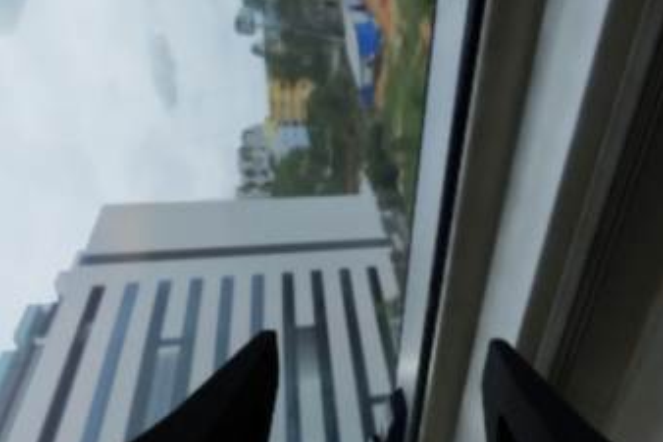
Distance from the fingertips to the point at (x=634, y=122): 201 millimeters.
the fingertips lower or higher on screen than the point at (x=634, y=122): Lower.
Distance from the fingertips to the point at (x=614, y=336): 302 millimeters.
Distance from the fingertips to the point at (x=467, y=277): 275 millimeters.
